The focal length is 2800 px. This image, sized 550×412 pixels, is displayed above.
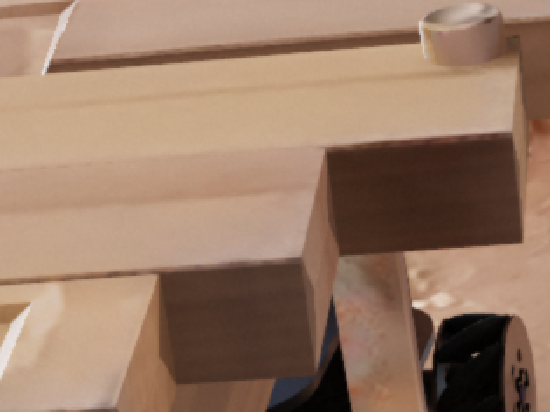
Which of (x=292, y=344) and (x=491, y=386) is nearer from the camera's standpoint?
(x=292, y=344)

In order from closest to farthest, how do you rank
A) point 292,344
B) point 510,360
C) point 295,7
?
point 292,344
point 295,7
point 510,360

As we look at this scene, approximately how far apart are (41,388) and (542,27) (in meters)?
0.35

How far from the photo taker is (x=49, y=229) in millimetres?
1022

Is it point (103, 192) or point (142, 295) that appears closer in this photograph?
point (142, 295)

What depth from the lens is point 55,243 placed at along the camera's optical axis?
1.01 metres

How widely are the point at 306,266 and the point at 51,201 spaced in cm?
11.6

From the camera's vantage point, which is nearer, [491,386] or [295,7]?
[295,7]

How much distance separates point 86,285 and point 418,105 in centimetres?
18.3

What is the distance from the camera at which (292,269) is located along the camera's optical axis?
0.97 m

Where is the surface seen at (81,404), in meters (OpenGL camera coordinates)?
(-0.061, -0.063, -0.886)

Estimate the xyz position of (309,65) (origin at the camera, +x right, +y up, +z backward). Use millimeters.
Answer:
(14, 58, -1148)

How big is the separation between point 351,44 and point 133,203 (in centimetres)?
18.0

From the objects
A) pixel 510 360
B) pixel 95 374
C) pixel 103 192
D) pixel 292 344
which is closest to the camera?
pixel 95 374

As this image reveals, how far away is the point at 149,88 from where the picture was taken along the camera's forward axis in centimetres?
114.8

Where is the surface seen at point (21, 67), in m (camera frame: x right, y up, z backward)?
(-0.111, 0.061, -1.224)

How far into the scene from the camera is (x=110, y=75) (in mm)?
1167

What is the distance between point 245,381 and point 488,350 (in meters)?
1.35

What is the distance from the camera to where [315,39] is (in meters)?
1.18

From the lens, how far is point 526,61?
1175 millimetres

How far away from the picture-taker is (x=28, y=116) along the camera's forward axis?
1135 millimetres

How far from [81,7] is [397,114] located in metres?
0.22

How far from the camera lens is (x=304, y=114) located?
3.601 feet
